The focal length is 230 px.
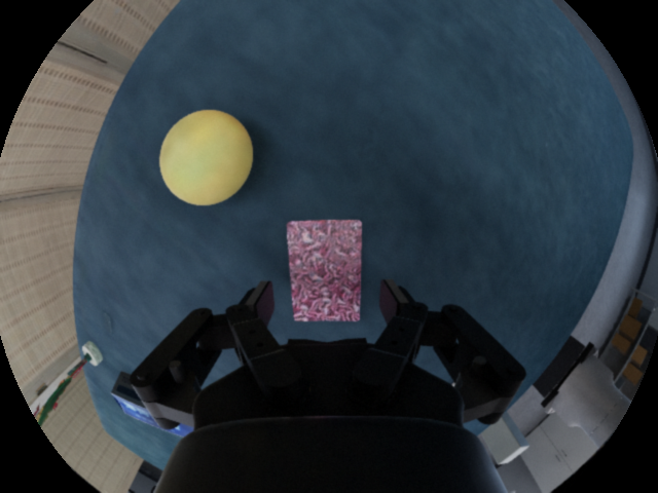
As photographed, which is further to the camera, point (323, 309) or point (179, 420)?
point (323, 309)

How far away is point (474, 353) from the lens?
0.234 feet

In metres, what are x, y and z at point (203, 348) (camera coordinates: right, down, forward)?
(-0.063, 0.051, 0.099)

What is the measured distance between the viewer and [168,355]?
0.07 meters

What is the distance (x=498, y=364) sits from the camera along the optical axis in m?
0.06

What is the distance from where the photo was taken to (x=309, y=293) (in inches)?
7.30

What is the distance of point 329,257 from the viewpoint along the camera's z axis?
0.18 meters

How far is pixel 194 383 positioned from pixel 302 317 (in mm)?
129

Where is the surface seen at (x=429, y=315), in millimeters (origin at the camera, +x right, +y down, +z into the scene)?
(50, 35, 107)

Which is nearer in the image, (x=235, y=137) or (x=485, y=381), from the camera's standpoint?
(x=485, y=381)

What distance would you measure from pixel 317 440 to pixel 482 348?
7.7 centimetres

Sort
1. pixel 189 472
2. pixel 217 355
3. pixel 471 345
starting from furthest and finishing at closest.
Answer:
pixel 217 355 > pixel 471 345 > pixel 189 472

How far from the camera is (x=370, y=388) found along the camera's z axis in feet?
0.17

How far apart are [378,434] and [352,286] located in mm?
160

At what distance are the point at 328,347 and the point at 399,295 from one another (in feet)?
0.19

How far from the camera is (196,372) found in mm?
79

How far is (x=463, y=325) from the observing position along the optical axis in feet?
0.29
